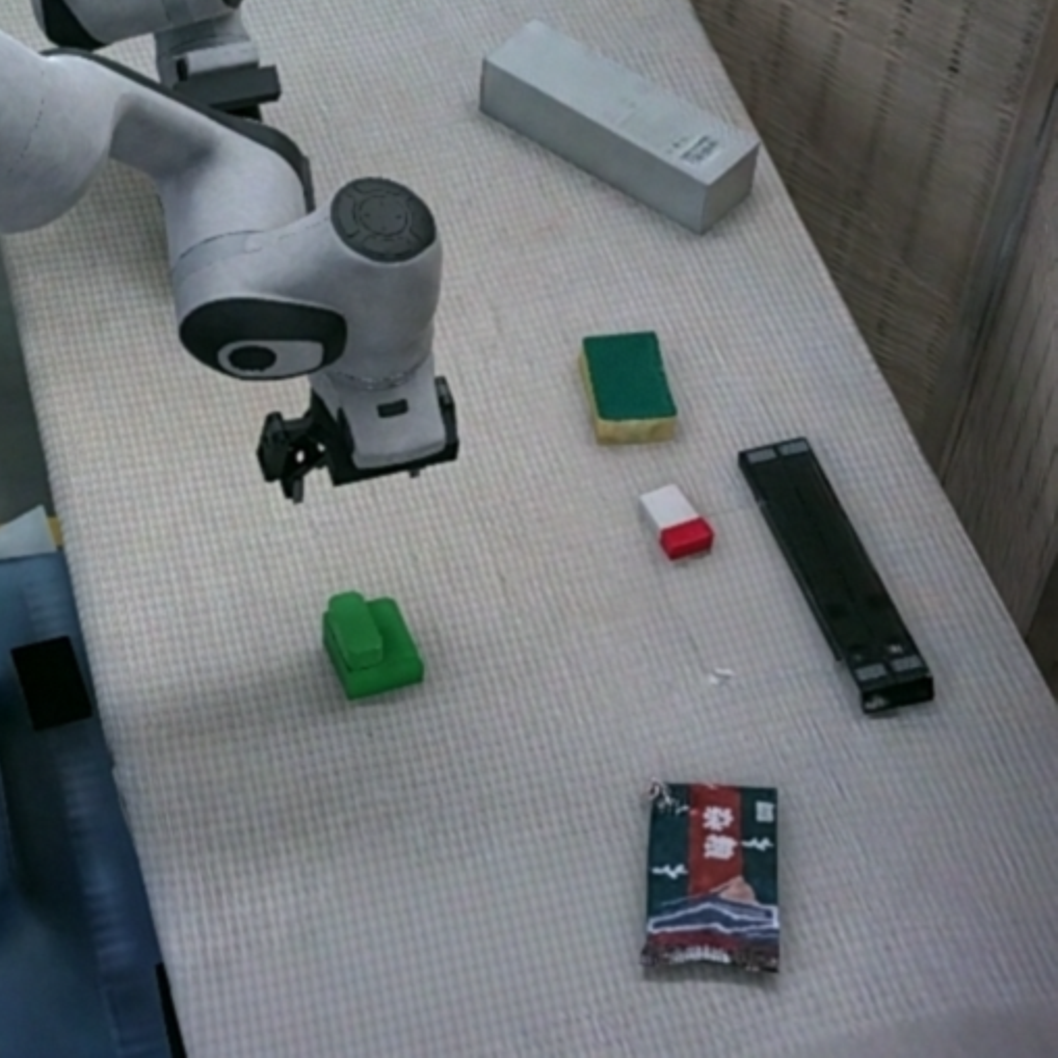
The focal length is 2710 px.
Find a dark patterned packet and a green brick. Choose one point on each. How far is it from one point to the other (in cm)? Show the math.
Dark patterned packet: pixel (722, 880), depth ≈ 197.8 cm
Green brick: pixel (354, 628), depth ≈ 208.7 cm
Difference across the image ≈ 31.9 cm
Depth difference = 208.7 - 197.8 = 10.9 cm
Distance = √(difference across the image² + depth difference²) = √(31.9² + 10.9²) = 33.7 cm
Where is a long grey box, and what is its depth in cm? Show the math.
Position in the image: (674, 179)
Edges: (488, 52), (745, 198)
Span in the image = √((745 - 488)² + (198 - 52)²) = 296 px
Real span ≈ 27.5 cm
Distance = focal length × real span / span in the image = 2710 × 27.5 / 296 = 251.8 cm
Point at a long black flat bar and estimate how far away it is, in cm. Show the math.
Position in the image: (840, 597)
Edges: (802, 592), (870, 557)
Span in the image = √((870 - 802)² + (592 - 557)²) = 76 px
Real span ≈ 6.3 cm
Distance = focal length × real span / span in the image = 2710 × 6.3 / 76 = 224.6 cm
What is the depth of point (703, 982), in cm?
194.5
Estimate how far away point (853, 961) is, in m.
1.95
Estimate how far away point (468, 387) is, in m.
2.33
